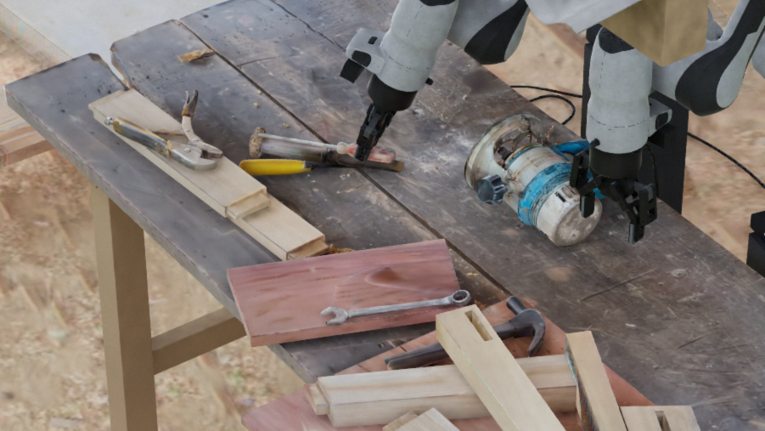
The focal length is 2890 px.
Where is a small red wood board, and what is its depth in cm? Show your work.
Position in the image: (369, 274)
Edges: (237, 308), (456, 276)
Size in pixels = sqrt((456 - 237)^2 + (308 - 276)^2) = 221 px
Real size ≈ 34.6 cm
Distance from the camera = focal length * real size / size in pixels = 2890 * 34.6 / 221 = 452.5 cm
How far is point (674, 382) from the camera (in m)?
4.352
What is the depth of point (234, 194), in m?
4.666
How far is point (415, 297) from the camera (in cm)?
445.9
